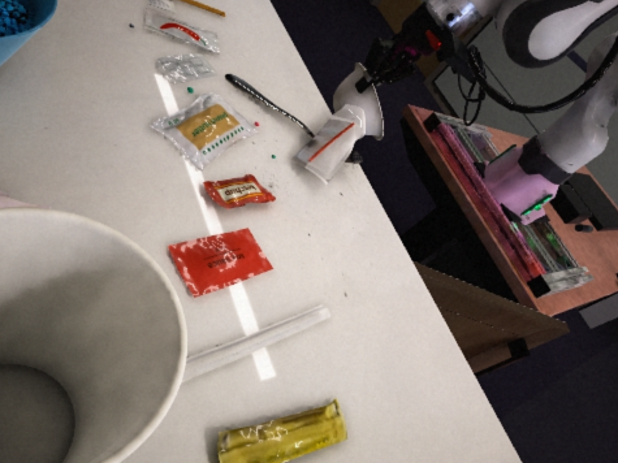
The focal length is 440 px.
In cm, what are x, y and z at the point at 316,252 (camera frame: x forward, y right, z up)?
(45.2, 0.8, -2.2)

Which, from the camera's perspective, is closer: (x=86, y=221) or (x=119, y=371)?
(x=86, y=221)

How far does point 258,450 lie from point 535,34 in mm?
633

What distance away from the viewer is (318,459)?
0.33 m

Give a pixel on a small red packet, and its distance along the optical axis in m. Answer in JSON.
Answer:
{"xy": [234, 193], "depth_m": 0.423}

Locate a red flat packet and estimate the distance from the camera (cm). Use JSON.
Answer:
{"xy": [219, 259], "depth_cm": 37.4}

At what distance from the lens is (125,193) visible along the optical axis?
366mm

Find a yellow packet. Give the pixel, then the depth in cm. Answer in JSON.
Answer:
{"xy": [318, 423], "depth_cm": 33.4}

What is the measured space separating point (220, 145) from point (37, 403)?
0.30 m

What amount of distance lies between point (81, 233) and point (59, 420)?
10.9 centimetres

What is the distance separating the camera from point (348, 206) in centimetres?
52.8

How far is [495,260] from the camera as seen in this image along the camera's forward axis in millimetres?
975

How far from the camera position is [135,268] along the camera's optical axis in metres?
0.17

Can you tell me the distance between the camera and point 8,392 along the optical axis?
8.14 inches

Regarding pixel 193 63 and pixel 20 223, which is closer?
pixel 20 223

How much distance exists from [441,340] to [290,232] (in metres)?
0.20

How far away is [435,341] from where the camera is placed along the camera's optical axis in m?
0.48

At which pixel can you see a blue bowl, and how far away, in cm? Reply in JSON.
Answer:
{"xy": [40, 8], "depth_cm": 35.7}

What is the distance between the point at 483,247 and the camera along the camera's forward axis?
101.2 centimetres

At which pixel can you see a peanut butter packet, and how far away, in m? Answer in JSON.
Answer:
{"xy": [199, 133], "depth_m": 0.443}

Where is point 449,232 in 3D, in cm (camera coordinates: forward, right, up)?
(108.4, 34.4, -0.2)

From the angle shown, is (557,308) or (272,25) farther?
(557,308)
